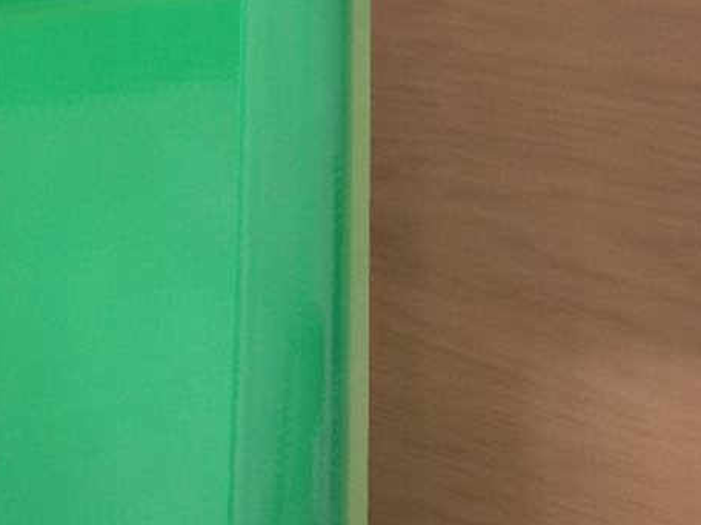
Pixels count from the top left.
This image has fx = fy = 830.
<question>how far between the point at (59, 264) and the point at (337, 125)
Measure in centimeters. Number only.</question>
<answer>17.6</answer>
<question>Along the viewing direction, how far away is the point at (360, 163) in centimeters? Number only.</question>
<answer>10.0</answer>
<question>camera to the point at (423, 171) distance pls
Measure in centimeters. Number only.</question>
<answer>25.4</answer>
<question>Find the distance between the point at (423, 171) and the point at (455, 63). Measure in centimeters. Number only.</question>
<answer>3.5</answer>
<question>Compute the depth of the point at (77, 103) in camera coordinates. Measure in centimeters. Number only.</question>
<answer>25.3</answer>
<question>Tell me if the point at (455, 63) is farther away than the point at (337, 125). Answer yes or no.</question>
<answer>Yes.</answer>
